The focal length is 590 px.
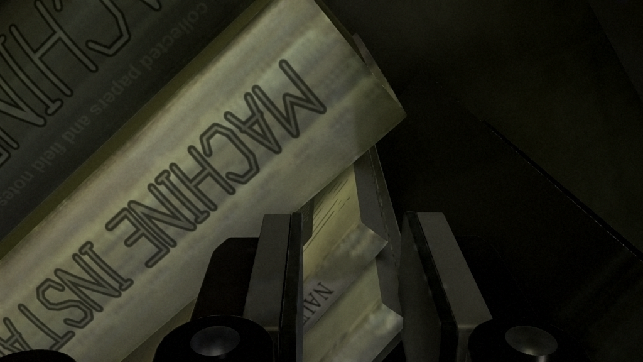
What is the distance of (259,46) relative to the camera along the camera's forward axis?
13.3 cm

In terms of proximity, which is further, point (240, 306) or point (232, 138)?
point (232, 138)

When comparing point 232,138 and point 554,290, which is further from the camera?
point 232,138

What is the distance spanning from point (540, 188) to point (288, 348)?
0.067 m

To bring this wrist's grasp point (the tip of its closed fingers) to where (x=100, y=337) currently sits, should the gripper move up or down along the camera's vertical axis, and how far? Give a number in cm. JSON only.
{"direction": "down", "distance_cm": 2.7}

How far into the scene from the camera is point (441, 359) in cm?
6.9

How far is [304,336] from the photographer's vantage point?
0.123 metres

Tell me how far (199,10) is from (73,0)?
0.026 m

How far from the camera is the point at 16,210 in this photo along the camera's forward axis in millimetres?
141

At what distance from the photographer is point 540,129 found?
308mm

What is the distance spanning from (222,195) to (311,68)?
3.7 cm

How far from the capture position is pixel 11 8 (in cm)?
12.8

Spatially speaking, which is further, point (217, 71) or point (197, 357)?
point (217, 71)

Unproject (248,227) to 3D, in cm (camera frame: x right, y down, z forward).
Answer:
(-1.8, 1.2, 14.7)

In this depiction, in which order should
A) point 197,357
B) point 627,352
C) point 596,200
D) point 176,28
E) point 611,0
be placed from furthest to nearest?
point 596,200 → point 611,0 → point 176,28 → point 627,352 → point 197,357

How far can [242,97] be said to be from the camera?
0.135 m

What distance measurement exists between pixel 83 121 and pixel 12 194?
0.026 m

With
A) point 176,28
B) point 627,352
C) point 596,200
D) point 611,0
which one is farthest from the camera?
point 596,200

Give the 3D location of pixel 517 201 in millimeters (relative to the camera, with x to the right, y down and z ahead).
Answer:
(39, 4, 119)

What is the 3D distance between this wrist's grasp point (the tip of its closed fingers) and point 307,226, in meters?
0.041

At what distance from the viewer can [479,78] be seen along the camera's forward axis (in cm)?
30.0

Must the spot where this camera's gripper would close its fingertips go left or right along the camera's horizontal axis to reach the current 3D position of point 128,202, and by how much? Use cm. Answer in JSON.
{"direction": "left", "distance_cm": 5.1}

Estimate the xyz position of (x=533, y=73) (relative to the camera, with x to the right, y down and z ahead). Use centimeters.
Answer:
(10.7, -5.4, 29.9)

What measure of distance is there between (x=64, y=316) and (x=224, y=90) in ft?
0.236

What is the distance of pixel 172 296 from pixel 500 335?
0.356 ft

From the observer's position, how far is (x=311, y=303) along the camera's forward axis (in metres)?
0.118

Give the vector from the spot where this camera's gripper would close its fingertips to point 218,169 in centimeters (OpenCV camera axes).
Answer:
(-2.9, -1.6, 3.3)
